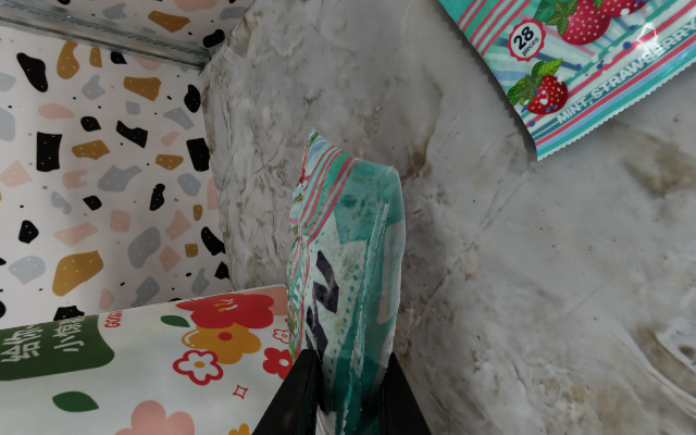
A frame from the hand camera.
Q: depth check: the teal mint snack bag @ (340,187) vs the surface at (90,8), which is farther
A: the surface at (90,8)
Q: Pick the farther one: the surface at (623,270) or the surface at (237,243).
A: the surface at (237,243)
Q: Give the depth of the surface at (143,251) relative to the camera.
A: 49.5 centimetres
Q: If I'm looking through this camera, how far away is the surface at (30,211)?
A: 42.3 centimetres
Q: I'm trying to tell which is farther from the camera, the surface at (580,281) or the surface at (95,86).
A: the surface at (95,86)
